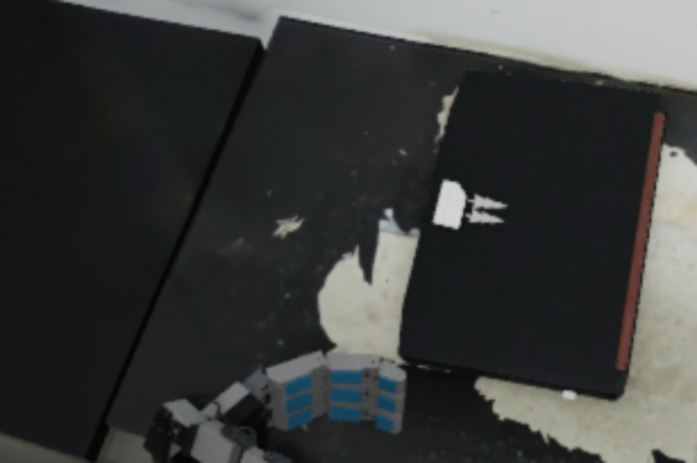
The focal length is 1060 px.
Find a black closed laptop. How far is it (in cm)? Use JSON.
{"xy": [511, 153], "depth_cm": 131.1}
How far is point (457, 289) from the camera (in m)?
1.246
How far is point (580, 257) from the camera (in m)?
1.242
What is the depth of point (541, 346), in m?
1.203
